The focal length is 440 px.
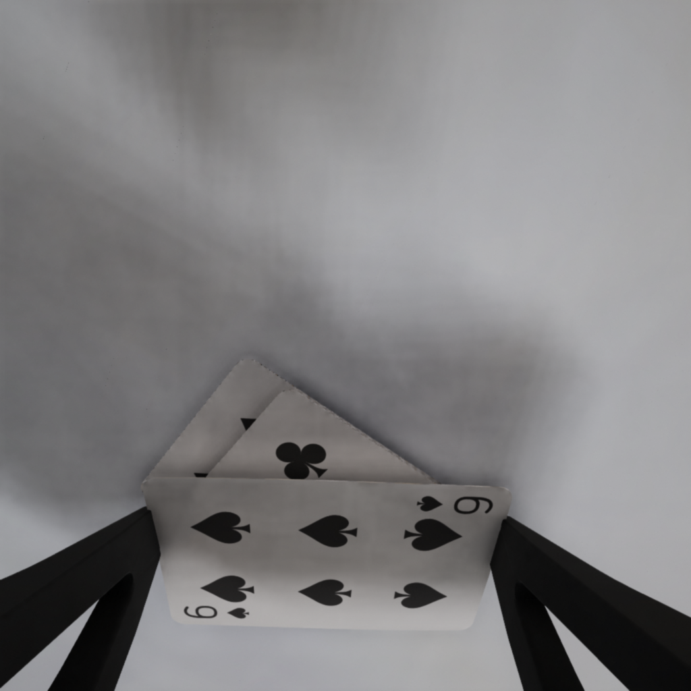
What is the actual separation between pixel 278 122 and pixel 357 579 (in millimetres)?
108

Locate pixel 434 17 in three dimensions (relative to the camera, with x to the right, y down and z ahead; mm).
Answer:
(15, -55, 74)

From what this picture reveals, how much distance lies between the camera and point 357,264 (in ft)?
0.306

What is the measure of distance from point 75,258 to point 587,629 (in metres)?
0.118

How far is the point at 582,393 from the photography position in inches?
4.22

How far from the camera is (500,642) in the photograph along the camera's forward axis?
0.153m

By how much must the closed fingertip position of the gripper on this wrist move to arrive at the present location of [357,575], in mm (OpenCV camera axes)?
(7, 13, 4)

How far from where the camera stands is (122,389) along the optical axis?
0.353 feet

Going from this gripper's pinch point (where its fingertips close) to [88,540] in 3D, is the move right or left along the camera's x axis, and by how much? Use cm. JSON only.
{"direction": "left", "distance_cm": 4.4}

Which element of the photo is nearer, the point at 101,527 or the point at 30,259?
the point at 30,259

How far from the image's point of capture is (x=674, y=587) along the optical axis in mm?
140

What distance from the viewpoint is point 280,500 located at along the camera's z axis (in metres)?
0.100

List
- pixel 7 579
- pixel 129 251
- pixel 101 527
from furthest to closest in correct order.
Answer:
1. pixel 101 527
2. pixel 129 251
3. pixel 7 579

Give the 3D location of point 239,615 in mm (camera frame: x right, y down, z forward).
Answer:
(-29, 74, 120)

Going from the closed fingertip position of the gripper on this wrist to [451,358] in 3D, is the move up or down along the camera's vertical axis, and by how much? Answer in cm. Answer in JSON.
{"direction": "up", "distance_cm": 4.3}

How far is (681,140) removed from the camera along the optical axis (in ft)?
0.270

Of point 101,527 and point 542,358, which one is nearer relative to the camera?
point 542,358

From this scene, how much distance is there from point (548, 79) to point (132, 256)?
0.286ft

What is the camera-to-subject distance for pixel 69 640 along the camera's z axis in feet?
0.506

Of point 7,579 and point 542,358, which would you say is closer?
point 7,579

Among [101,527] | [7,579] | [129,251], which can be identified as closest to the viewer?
[7,579]

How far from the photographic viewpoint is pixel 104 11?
7.4cm

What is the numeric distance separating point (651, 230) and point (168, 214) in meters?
0.099

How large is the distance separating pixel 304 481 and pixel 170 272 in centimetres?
5.4

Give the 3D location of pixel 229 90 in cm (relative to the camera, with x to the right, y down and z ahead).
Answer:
(-2.1, -4.6, 7.9)

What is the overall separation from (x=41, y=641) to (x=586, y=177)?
12.1 centimetres

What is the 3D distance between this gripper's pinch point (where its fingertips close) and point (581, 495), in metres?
0.072
